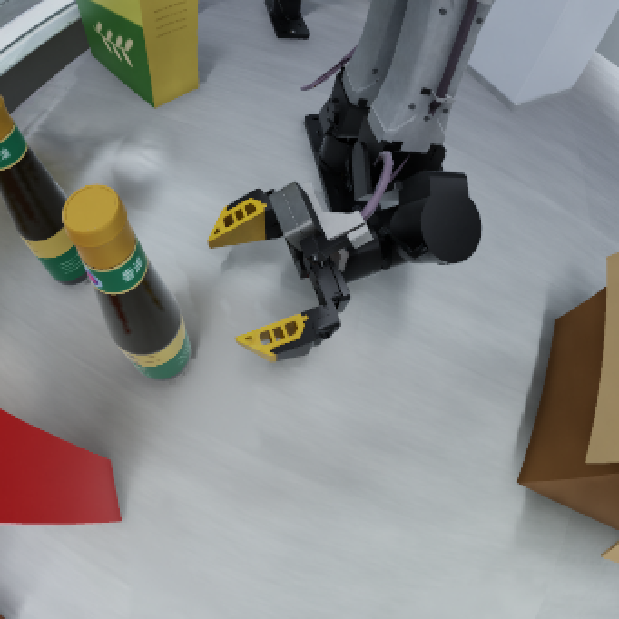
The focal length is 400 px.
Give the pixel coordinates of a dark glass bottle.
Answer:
(140,322)

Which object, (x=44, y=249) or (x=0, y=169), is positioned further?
(x=44, y=249)

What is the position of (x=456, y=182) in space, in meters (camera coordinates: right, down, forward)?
(0.116, -0.094, 0.286)

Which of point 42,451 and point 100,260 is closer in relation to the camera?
point 100,260

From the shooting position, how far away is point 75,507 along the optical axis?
234 millimetres

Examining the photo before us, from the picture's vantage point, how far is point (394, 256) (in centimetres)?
35.9

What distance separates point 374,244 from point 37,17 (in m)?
0.694

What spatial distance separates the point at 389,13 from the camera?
0.923ft

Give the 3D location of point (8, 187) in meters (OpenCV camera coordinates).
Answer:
(-0.244, -0.095, 0.251)

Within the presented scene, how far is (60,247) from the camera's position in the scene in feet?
1.107

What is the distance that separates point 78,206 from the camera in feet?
0.554

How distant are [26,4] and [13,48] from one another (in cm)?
17.9

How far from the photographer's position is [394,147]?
0.322 m

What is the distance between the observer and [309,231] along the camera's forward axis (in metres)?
0.275

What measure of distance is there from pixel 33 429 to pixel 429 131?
1.231ft

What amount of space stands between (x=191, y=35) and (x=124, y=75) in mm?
152

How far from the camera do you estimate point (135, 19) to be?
39.5 centimetres

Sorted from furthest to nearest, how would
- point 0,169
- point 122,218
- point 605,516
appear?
point 605,516
point 0,169
point 122,218
